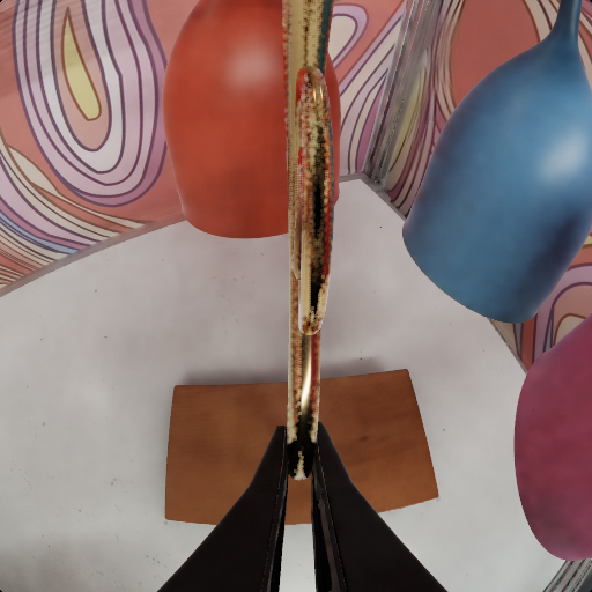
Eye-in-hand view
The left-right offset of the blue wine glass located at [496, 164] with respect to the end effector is 61 mm to the right.
